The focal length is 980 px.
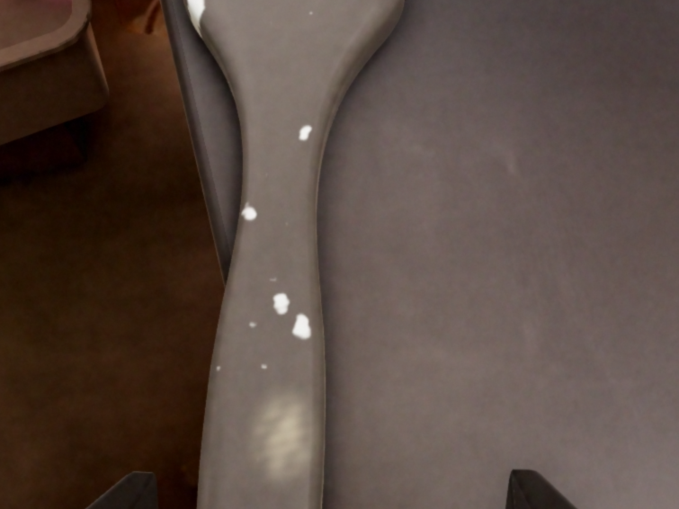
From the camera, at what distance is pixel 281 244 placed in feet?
0.50

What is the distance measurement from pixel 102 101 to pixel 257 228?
44.6 centimetres

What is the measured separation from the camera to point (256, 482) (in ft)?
0.47

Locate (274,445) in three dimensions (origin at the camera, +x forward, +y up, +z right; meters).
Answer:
(0.143, -0.028, -0.009)

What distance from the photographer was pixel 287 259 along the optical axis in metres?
0.15

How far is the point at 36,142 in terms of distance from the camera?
24.55 inches

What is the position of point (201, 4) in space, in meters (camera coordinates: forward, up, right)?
(0.164, 0.042, -0.023)

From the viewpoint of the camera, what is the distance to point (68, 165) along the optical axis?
2.183ft

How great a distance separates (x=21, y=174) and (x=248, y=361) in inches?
22.03

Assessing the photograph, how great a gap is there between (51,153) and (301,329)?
53.2 centimetres

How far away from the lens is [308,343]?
5.83 inches

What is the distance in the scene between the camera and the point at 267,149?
0.16 meters

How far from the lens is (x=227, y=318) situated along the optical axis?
14.9cm

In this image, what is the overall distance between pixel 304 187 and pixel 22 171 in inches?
21.52

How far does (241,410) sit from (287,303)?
0.057 ft

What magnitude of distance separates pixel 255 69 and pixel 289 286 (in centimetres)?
3.7

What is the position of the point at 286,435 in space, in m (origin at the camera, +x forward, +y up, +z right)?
(0.144, -0.026, -0.008)

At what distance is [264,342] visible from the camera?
0.15 metres
